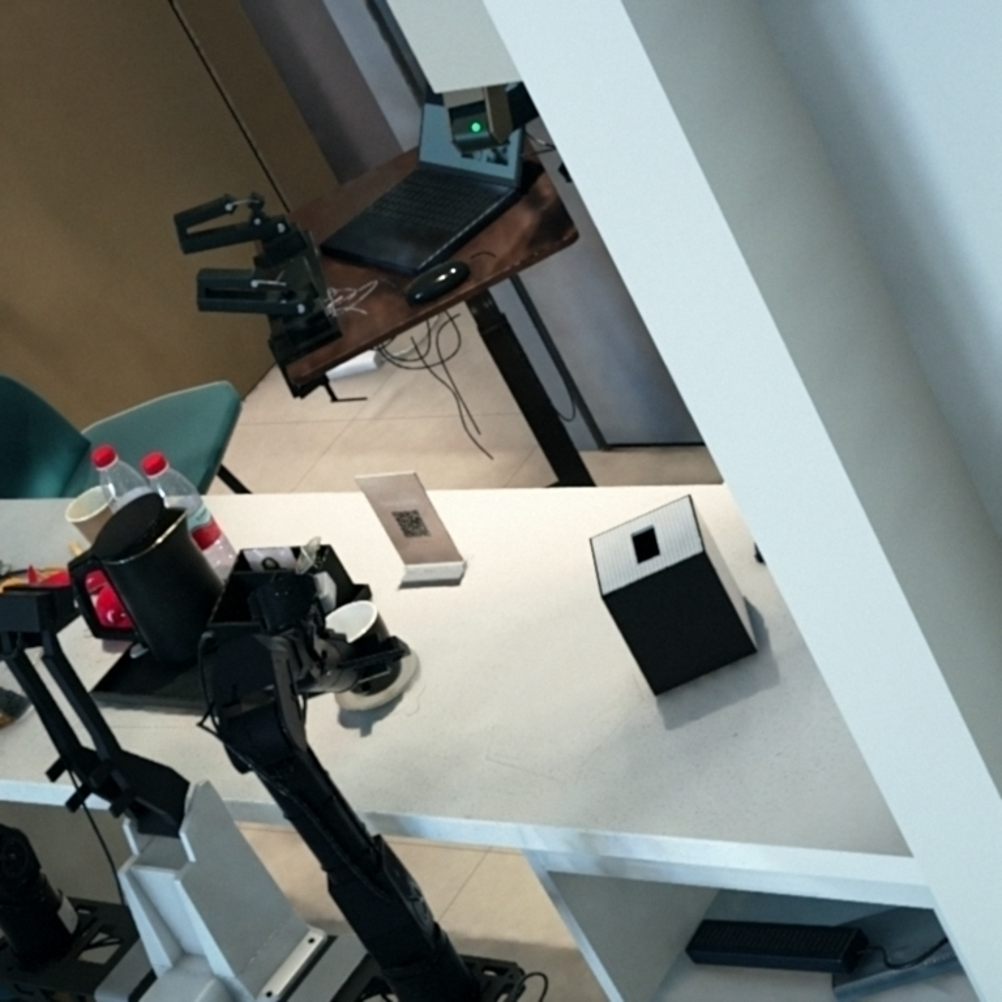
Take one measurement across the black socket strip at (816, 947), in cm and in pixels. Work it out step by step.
Actual span ≈ 5.5 cm
Opposite edges: (815, 971), (818, 925)
Span in the image = √((818 − 815)² + (971 − 925)²) = 46 px
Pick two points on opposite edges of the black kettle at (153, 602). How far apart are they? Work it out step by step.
Actual span ≈ 21.7 cm
Opposite edges: (112, 516), (184, 664)
Span in the image = √((184 − 112)² + (664 − 516)²) = 165 px
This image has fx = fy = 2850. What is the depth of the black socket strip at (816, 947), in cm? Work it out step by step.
Distance = focal length × actual span ÷ span in the image = 2850 × 5.5 ÷ 46 = 340.8 cm
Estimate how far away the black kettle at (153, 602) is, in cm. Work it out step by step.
Distance = focal length × actual span ÷ span in the image = 2850 × 21.7 ÷ 165 = 374.8 cm
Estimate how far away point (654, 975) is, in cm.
338.8
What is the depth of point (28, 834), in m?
4.510
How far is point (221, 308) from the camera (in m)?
4.541
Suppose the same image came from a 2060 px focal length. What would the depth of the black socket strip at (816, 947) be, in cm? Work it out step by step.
Distance = focal length × actual span ÷ span in the image = 2060 × 5.5 ÷ 46 = 246.3 cm
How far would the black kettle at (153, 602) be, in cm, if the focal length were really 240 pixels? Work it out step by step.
Distance = focal length × actual span ÷ span in the image = 240 × 21.7 ÷ 165 = 31.6 cm
